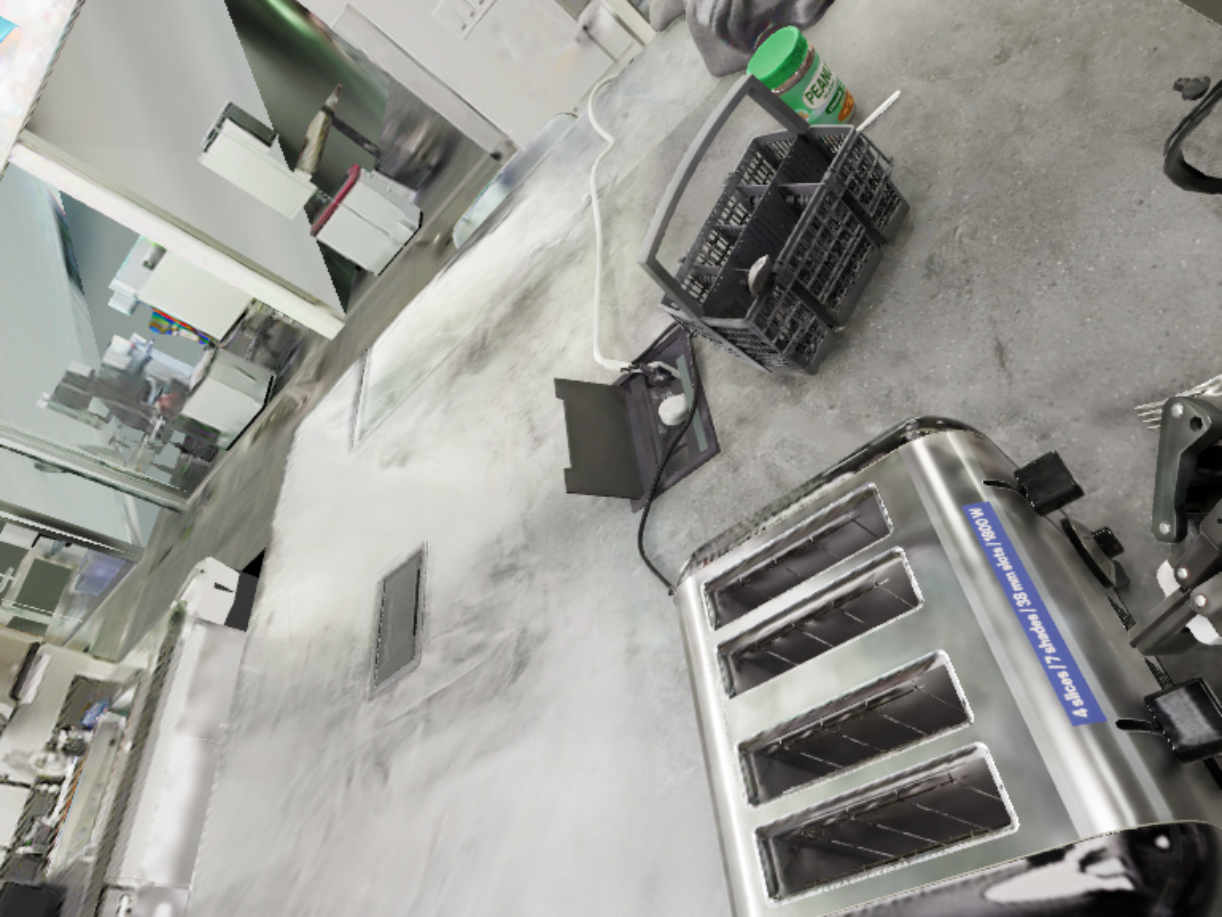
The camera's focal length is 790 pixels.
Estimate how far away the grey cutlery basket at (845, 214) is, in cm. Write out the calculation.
Real size ≈ 24.2 cm
Opposite edges: (708, 340), (829, 124)
Size in pixels = sqrt((829 - 708)^2 + (340 - 124)^2) = 248 px
Depth = focal length * real size / size in pixels = 790 * 24.2 / 248 = 77.1 cm
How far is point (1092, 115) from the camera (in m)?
0.705
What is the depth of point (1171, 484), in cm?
31.6
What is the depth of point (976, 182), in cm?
77.0
